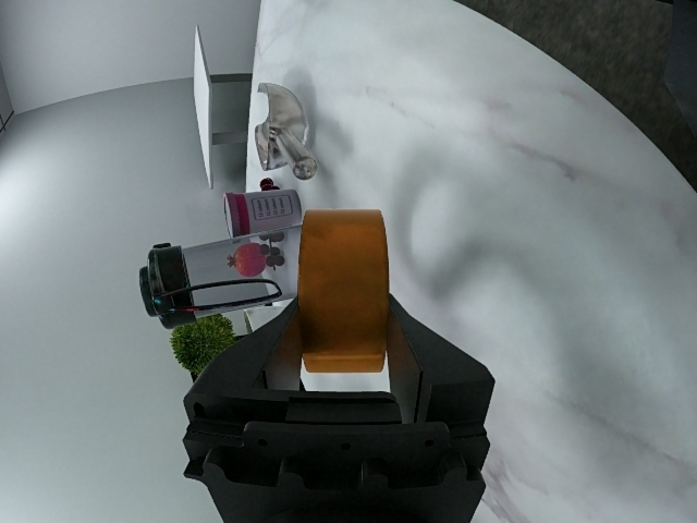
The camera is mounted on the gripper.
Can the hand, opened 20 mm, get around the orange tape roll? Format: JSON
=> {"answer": false}
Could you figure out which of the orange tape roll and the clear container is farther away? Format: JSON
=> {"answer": "clear container"}
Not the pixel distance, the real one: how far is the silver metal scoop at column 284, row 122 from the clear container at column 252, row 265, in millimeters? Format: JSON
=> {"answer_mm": 154}
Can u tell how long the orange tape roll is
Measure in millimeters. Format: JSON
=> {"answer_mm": 84}
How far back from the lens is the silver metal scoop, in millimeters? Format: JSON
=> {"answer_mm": 324}
